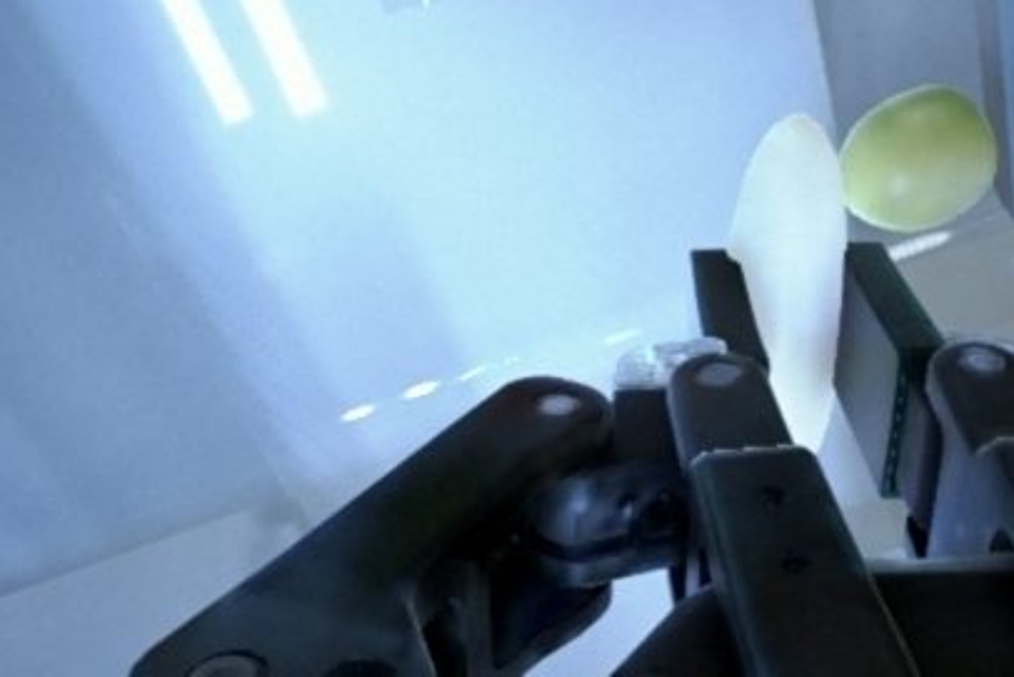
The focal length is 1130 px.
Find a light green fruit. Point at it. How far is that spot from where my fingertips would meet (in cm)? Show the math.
Where the fingertips would meet: at (779, 309), depth ≈ 17.3 cm
Light green fruit: at (947, 153), depth ≈ 30.1 cm
Forward = object depth - fingertip depth = 30.1 - 17.3 = 12.8 cm
Right of the fingertips ≈ 6.3 cm
Down from the fingertips ≈ -4.2 cm
Distance = √(forward² + right² + down²) = √(12.8² + 6.3² + (-4.2)²) = 14.9 cm
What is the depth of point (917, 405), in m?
0.13
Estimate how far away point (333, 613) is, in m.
0.09
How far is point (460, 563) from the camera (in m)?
0.10
